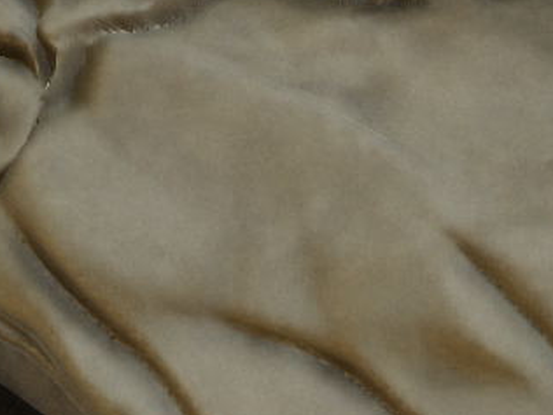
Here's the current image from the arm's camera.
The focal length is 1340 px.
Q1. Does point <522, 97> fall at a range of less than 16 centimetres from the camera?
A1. no

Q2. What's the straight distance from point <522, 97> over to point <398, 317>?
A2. Roughly 4 centimetres in a straight line.

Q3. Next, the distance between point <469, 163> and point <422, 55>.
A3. Straight line: 2 centimetres.

